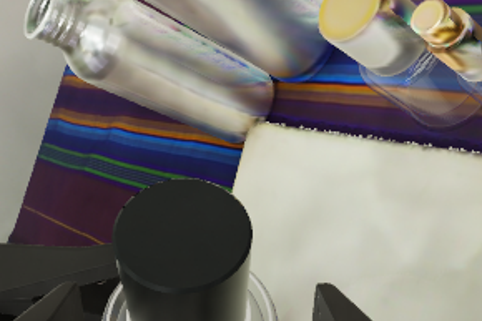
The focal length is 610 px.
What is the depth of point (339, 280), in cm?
30.5
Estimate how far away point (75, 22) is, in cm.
31.7
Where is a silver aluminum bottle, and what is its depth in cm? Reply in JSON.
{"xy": [135, 35], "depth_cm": 32.6}
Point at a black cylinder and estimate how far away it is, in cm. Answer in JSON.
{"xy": [162, 266], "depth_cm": 11.3}
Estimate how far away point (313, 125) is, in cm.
35.9
